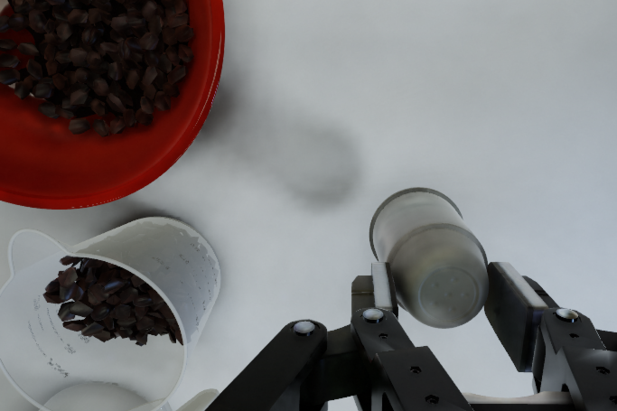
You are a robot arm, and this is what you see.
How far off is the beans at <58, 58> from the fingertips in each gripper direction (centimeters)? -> 17.9 cm left, 8.2 cm up, 9.1 cm forward.
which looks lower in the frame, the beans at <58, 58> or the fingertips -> The fingertips.
